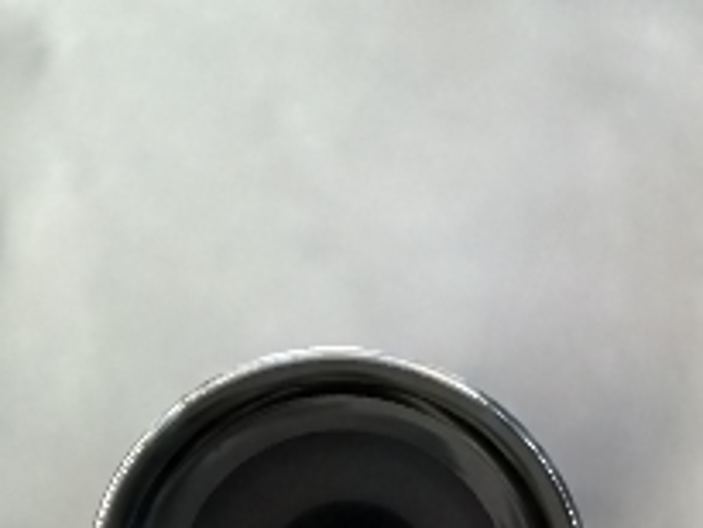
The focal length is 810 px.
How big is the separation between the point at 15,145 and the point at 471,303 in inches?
7.33

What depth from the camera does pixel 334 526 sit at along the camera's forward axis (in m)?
0.236

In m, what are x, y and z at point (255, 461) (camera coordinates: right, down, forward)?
(-0.019, 0.039, 0.155)

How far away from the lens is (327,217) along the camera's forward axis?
0.936 feet

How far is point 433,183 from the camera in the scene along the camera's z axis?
0.290 m

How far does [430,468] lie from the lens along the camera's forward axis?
6.18 inches

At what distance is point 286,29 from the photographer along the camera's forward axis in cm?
31.8

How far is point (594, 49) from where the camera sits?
314mm

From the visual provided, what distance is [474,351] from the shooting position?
10.47 inches

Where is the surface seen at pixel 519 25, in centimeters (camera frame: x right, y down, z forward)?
(6.9, -9.9, 31.8)

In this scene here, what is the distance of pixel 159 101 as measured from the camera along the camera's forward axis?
305 mm

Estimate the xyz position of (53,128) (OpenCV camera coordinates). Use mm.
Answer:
(-118, -53, 302)

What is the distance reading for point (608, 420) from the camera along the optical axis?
25.6 centimetres

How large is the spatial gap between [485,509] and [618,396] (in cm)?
12.8
